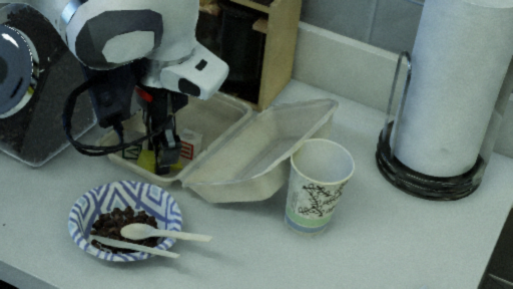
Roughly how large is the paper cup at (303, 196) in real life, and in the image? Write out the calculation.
Actual span ≈ 13.6 cm
Edges: (288, 228), (332, 141)
Span in the image = √((332 − 288)² + (228 − 141)²) = 97 px
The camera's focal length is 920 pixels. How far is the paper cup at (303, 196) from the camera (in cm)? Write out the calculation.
Distance from the camera = focal length × actual span / span in the image = 920 × 13.6 / 97 = 129.0 cm
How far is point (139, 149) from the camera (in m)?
1.365
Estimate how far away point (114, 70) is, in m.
1.217
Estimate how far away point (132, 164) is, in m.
1.323
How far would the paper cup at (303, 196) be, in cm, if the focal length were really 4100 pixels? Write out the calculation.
Distance from the camera = focal length × actual span / span in the image = 4100 × 13.6 / 97 = 574.8 cm
